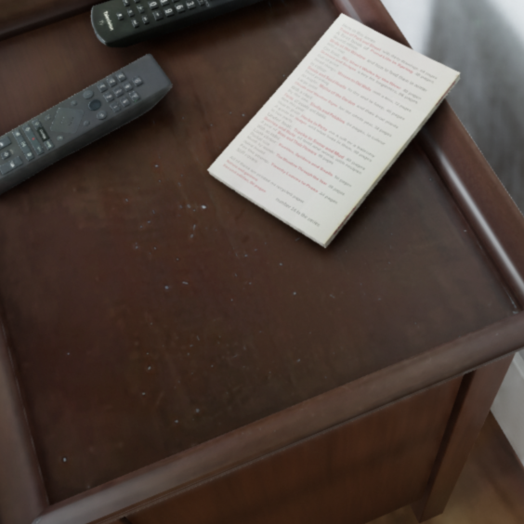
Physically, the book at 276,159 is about 18.8 cm in length.
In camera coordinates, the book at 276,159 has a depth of 70.7 cm.
